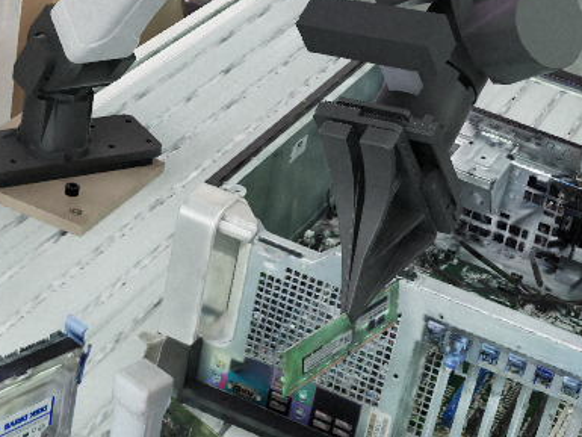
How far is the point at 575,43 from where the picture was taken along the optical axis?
0.975 meters

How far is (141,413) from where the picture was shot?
1022 mm

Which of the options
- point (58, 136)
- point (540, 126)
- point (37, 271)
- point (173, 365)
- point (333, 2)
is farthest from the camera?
point (540, 126)

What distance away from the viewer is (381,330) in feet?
3.400

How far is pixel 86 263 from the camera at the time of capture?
1418 mm

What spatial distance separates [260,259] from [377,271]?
191 mm

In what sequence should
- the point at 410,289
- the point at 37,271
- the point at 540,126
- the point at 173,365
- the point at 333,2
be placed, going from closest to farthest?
1. the point at 333,2
2. the point at 410,289
3. the point at 173,365
4. the point at 37,271
5. the point at 540,126

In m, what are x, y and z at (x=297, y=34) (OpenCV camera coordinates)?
(0.007, -0.216, 1.894)

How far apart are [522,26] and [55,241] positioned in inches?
24.15

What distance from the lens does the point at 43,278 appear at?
1364mm

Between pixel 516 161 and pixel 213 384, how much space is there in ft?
1.305

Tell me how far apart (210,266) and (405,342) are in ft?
0.558

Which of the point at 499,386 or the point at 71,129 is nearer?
the point at 499,386

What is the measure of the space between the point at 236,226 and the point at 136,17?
25.9cm

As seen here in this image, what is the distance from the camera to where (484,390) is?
1298 millimetres

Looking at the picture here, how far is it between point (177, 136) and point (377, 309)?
639 mm

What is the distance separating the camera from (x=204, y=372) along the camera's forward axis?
1.243 meters

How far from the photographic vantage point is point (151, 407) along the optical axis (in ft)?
3.366

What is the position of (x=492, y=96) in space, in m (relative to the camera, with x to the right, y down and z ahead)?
(0.230, -0.140, 1.845)

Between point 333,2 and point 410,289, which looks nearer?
point 333,2

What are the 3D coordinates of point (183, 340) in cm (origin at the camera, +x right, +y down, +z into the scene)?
(-8.1, 9.2, 121.8)

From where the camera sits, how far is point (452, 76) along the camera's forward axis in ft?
3.288

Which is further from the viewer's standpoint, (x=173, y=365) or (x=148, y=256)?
(x=148, y=256)
